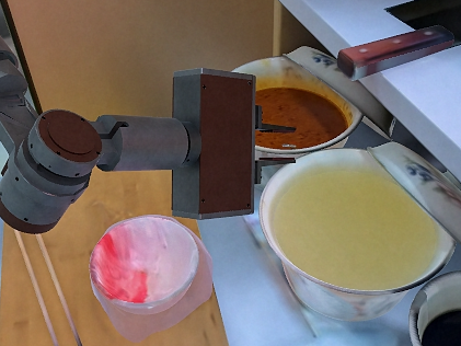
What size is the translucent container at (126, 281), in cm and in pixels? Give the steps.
Actual size ≈ 14.3 cm
Edge pixels: (99, 301), (201, 240)
Size in pixels = √((201 - 99)² + (301 - 240)²) = 119 px
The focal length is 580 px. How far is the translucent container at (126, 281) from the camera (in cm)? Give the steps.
Depth = focal length × actual size / size in pixels = 580 × 14.3 / 119 = 69.7 cm
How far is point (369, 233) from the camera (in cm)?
69.2
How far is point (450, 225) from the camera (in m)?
0.643
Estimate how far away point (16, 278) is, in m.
0.782
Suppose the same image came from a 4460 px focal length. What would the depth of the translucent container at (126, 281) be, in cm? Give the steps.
Depth = focal length × actual size / size in pixels = 4460 × 14.3 / 119 = 535.9 cm
